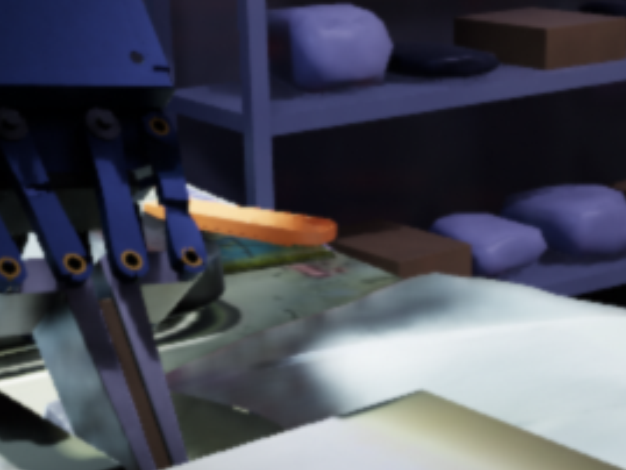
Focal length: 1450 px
Prompt: Is the orange utility knife at (208, 217) nearer to the camera than the point at (424, 385), or the other way round?
Response: The point at (424, 385).

Prompt: does the point at (164, 63) exceed 0.3 metres in distance from the camera
(yes/no)
Response: Yes.

Prompt: Estimate, in the real 3D scene, the distance from the point at (26, 431) to the orange utility knife at (208, 217). No need to be exact.
Response: Approx. 0.61 metres.

Prompt: depth of the point at (26, 431)
No need to be exact.
Response: Approx. 0.35 metres.

Prompt: The point at (424, 385) and the point at (427, 345): distance? No need to be exact.
Response: Approx. 0.06 metres.

Prompt: How far are the point at (417, 343) and the point at (371, 312) from each other? No need to be exact.
Response: Approx. 0.07 metres.

